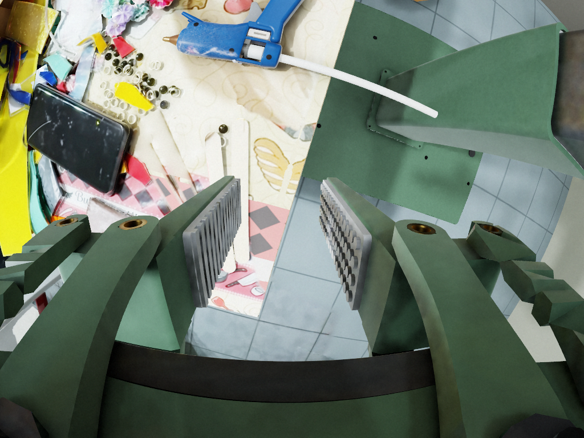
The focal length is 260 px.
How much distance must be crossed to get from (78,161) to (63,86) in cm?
8.9

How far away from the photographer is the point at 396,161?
0.701 m

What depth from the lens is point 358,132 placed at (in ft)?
2.210

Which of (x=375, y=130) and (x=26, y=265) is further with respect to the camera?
(x=375, y=130)

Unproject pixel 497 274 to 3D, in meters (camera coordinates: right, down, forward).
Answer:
(0.046, 0.012, 0.046)

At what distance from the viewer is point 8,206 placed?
0.183 metres

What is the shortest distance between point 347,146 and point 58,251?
27.90 inches

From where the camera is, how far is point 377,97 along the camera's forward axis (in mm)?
630

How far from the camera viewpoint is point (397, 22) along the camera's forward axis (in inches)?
22.11

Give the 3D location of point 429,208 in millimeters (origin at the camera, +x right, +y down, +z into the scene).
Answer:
(434, -33, 752)

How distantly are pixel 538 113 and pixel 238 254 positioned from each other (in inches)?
13.19

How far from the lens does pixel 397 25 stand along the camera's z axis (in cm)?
56.6

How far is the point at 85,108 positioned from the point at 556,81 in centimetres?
46.0

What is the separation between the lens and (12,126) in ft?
0.545

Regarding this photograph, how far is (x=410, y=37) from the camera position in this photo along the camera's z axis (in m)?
0.576

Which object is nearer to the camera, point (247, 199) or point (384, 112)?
point (247, 199)

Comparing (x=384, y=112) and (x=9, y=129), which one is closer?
(x=9, y=129)
